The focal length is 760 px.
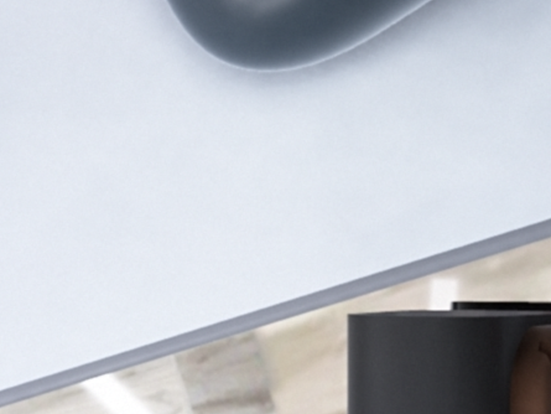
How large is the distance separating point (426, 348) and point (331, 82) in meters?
0.129

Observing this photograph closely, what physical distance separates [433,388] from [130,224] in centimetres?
13.9

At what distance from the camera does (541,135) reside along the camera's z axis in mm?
163

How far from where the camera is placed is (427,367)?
4.7 centimetres

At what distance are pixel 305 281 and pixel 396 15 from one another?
0.201 ft

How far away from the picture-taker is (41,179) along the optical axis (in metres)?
0.181

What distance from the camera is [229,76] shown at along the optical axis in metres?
0.173

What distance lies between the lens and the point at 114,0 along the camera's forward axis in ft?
0.580

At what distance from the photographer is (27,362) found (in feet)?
0.602

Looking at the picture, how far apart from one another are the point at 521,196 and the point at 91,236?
0.099 m

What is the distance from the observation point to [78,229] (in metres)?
0.180

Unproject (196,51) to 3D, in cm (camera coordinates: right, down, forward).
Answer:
(-1.8, -3.5, 17.4)

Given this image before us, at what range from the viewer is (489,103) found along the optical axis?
0.165 metres

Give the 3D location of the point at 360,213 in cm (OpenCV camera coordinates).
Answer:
(1.9, 0.2, 17.0)

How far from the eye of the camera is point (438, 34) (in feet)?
0.544

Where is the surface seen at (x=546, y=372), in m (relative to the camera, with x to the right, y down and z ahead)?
(0.018, 0.011, 0.048)
